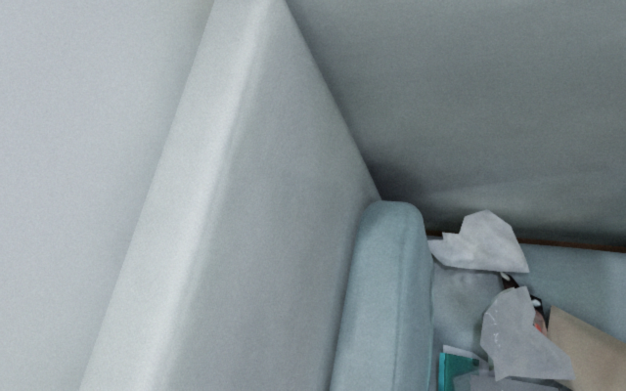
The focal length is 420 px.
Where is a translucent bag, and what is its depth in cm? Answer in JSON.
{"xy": [504, 324], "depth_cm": 62.9}
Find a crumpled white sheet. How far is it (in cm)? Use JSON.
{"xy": [484, 228], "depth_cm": 79.0}
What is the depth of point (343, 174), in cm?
60.2
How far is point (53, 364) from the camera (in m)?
0.285
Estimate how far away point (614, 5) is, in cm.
33.6
